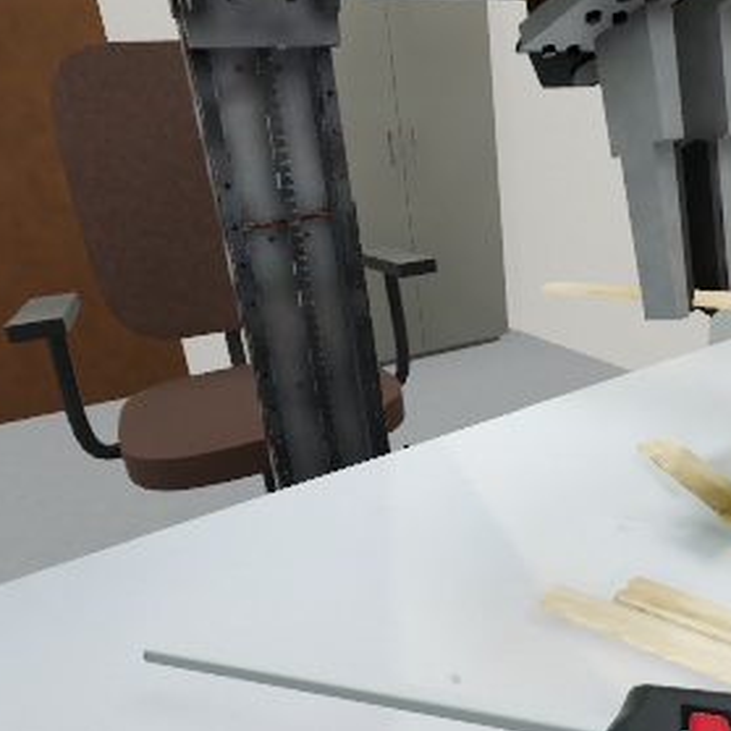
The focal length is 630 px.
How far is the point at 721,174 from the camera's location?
16.1 centimetres

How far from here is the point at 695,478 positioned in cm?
27.1

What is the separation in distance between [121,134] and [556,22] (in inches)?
50.64

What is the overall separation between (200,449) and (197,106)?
1.696ft

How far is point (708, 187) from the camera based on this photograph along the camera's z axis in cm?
16.2

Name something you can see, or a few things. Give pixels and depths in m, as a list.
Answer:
- wooden popsicle stick (708,297): 0.160 m

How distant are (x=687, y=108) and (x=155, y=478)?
0.951m

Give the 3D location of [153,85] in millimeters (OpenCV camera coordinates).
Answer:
(-389, -527, 1300)

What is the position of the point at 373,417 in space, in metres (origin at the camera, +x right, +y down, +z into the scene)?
(0.014, 0.066, 0.781)

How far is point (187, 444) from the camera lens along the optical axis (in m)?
1.026

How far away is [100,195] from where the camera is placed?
1290mm

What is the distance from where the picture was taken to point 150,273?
4.345 ft

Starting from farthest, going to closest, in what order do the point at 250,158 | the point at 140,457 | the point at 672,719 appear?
the point at 140,457 > the point at 250,158 > the point at 672,719

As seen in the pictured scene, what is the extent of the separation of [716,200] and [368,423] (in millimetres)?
647

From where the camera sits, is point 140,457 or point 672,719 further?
point 140,457

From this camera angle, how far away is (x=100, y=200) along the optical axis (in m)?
1.291

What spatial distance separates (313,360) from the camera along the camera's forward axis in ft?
2.446

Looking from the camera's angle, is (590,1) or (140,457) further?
(140,457)
